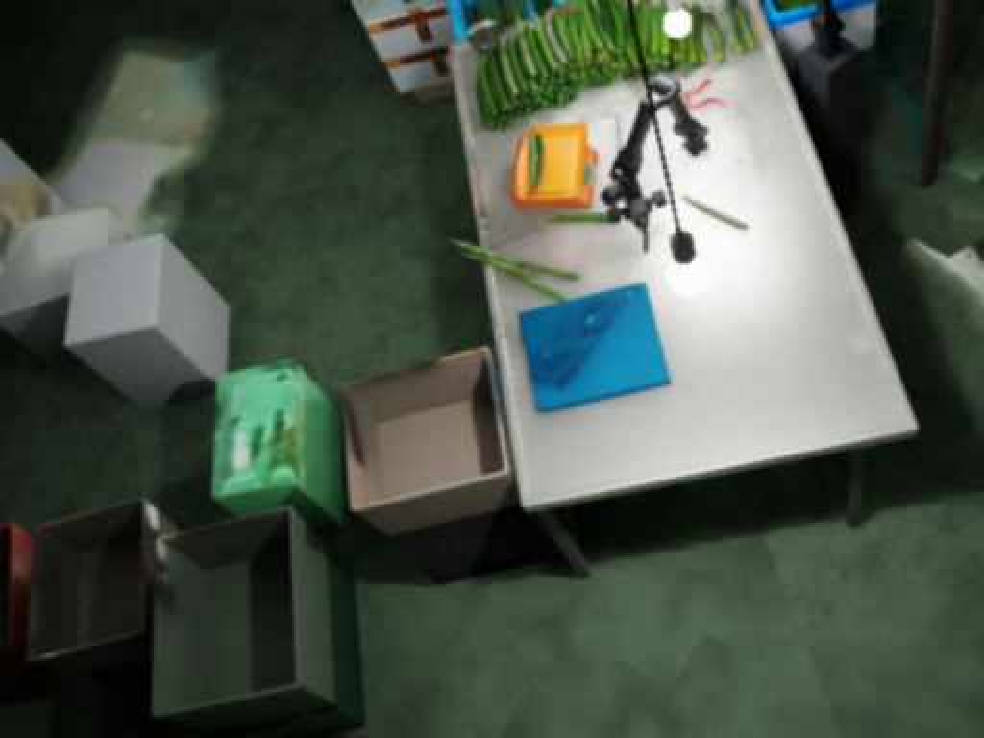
Input: With the gripper opened to 0.5m, will the orange box at (577, 193) fit between the fingers?
Output: yes
Input: Grasp planning: width of the blue board? Reply in plain English.
Output: My estimate is 0.4m.
Input: Guess how far the orange box at (577, 193) is from the lens. Reply in plain English.
Output: Its depth is about 3.5m.
